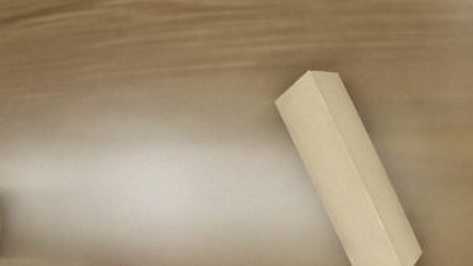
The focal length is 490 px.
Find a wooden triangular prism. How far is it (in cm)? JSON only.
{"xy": [358, 204], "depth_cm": 16.4}
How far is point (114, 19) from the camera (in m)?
0.19
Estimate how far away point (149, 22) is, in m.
0.19
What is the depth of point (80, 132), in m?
0.18
